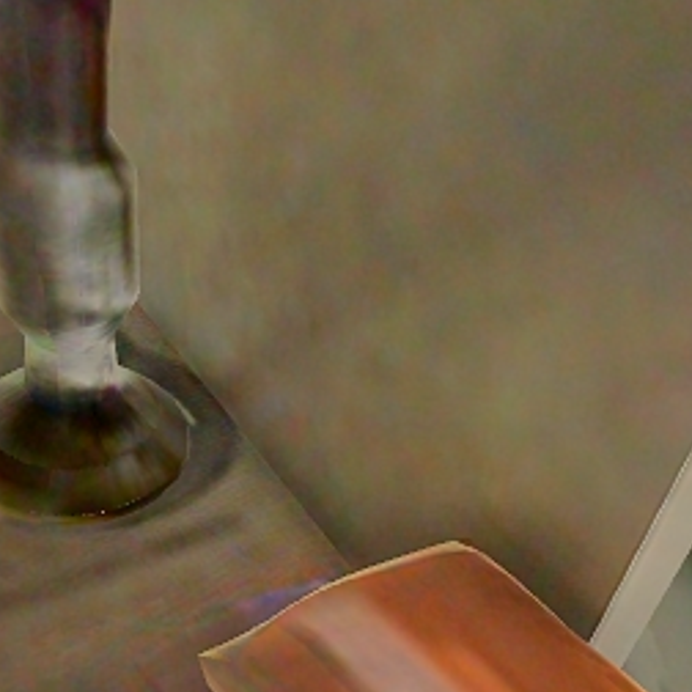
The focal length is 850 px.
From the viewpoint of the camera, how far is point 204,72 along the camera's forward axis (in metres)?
0.184

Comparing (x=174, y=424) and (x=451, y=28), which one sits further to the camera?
(x=174, y=424)

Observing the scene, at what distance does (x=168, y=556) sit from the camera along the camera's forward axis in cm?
17.0

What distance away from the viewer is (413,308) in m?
0.144

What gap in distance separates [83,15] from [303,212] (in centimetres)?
5.2

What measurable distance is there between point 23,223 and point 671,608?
157 mm

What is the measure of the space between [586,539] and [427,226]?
0.177 ft

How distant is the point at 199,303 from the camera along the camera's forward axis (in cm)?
21.3

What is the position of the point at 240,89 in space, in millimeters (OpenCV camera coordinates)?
(-22, -53, 174)

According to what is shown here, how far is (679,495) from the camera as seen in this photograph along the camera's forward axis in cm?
11.3

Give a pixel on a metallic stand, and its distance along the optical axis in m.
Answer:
[12, 454], 0.174 m

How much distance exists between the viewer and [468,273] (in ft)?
0.432

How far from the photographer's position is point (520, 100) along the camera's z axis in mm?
116

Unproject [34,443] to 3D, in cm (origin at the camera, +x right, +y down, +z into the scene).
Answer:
(-6.5, 2.0, 17.4)

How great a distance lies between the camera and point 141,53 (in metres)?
0.208

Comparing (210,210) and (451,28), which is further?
(210,210)

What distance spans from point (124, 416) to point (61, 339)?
2.6cm
